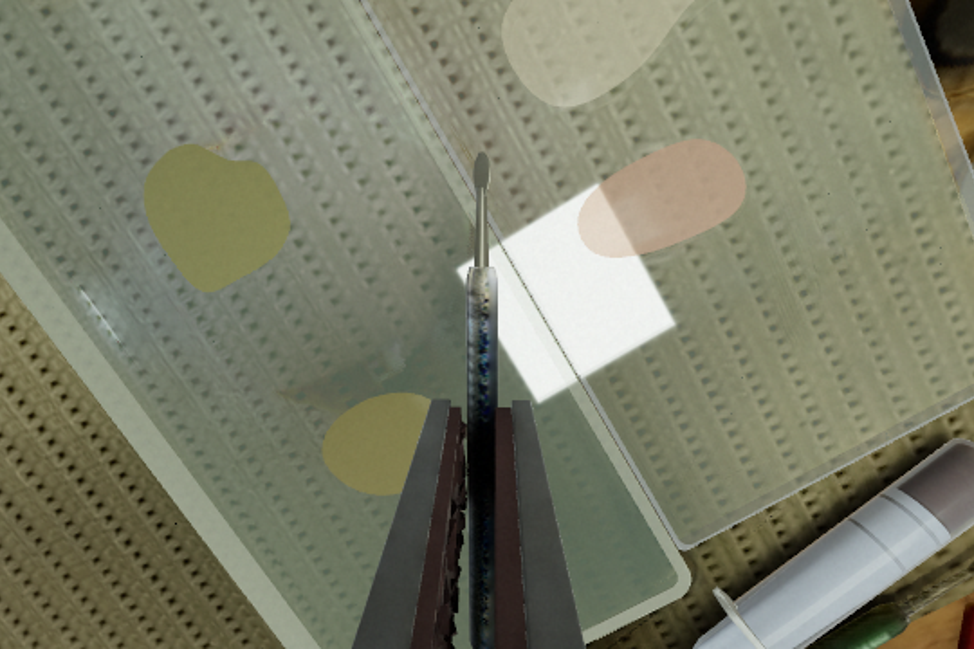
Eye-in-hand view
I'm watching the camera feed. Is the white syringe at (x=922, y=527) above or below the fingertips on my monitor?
below
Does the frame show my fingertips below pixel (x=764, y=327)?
yes
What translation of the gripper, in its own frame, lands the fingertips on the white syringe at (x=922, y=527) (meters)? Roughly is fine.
0.10 m right, 0.03 m down, 0.01 m forward
